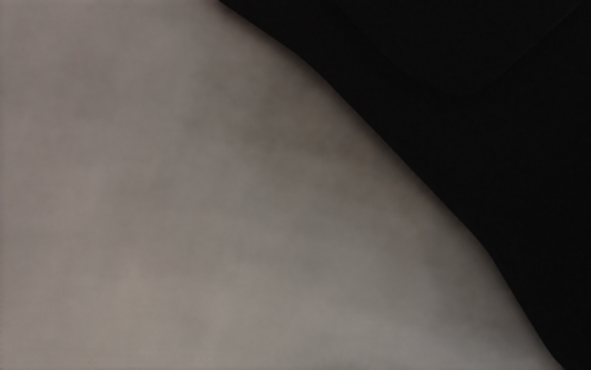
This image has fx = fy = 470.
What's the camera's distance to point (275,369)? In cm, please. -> 17.9 centimeters or so.
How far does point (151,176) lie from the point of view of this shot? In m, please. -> Estimated at 0.167 meters.
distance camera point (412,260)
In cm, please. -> Its depth is about 16.8 centimeters.
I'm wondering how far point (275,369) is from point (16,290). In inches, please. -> About 4.1 inches.
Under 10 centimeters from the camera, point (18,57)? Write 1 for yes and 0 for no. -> 0
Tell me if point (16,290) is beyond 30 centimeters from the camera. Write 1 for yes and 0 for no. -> 0
